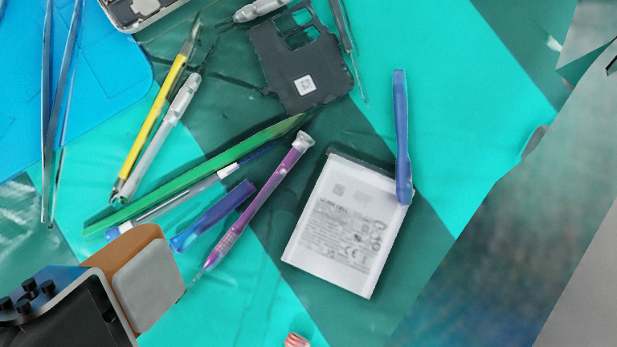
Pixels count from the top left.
Measure the straight-line distance from the point at (578, 67) to the silver tweezers seen at (46, 160). No need to be exact.
about 0.31 metres
Tell me if the blue handled screwdriver seen at (206, 223) is beyond 0.14 metres from the camera. Answer yes or no.
yes
what depth is the white phone battery seen at (352, 205) at
No need to be exact.
about 0.32 metres
What's the range from the camera to the blue repair mat seen at (96, 76)? No need to be exact.
about 0.34 metres
What is the distance between the camera and the black phone frame bracket seen at (317, 75)? No need to be exact.
about 0.33 metres
What distance separates the green plastic spudger seen at (157, 197) from the point at (356, 192)? No need to be exact.
about 0.11 metres
What distance is the silver tweezers seen at (46, 160) from the camera at? No need to be exact.
about 0.32 metres
Quick sanity check: the purple screwdriver seen at (212, 262) more than 0.2 metres out from the camera? Answer yes or no.
yes
